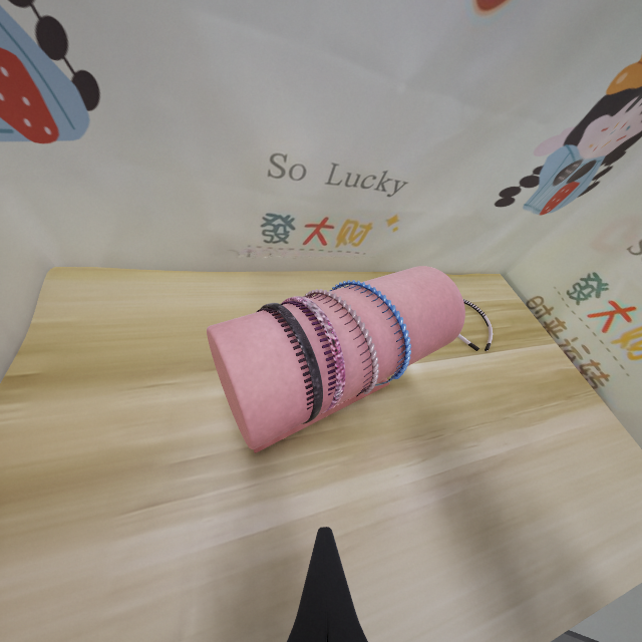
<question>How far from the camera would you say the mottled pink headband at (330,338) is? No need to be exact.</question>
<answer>approximately 21 cm</answer>
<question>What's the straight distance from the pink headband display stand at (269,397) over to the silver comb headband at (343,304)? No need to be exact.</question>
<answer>approximately 10 cm</answer>
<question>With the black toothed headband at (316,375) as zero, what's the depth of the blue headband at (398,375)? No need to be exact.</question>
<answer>approximately 7 cm</answer>
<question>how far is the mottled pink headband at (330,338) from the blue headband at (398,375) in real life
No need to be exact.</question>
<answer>approximately 10 cm</answer>
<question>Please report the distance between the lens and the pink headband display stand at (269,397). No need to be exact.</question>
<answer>approximately 19 cm</answer>
